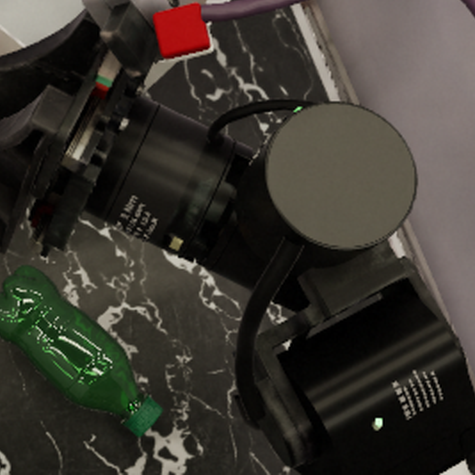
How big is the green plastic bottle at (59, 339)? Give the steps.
True span ≈ 14.7 cm
Opposite edges: (1, 286), (140, 414)
Span in the image = √((140 − 1)² + (414 − 286)²) = 189 px
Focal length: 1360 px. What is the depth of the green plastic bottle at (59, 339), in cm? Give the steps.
Distance from the camera = focal length × true span ÷ span in the image = 1360 × 14.7 ÷ 189 = 105.8 cm
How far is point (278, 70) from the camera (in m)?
1.212
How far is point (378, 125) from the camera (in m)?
0.512
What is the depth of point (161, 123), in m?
0.576
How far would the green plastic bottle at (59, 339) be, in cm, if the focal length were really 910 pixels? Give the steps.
Distance from the camera = focal length × true span ÷ span in the image = 910 × 14.7 ÷ 189 = 70.8 cm
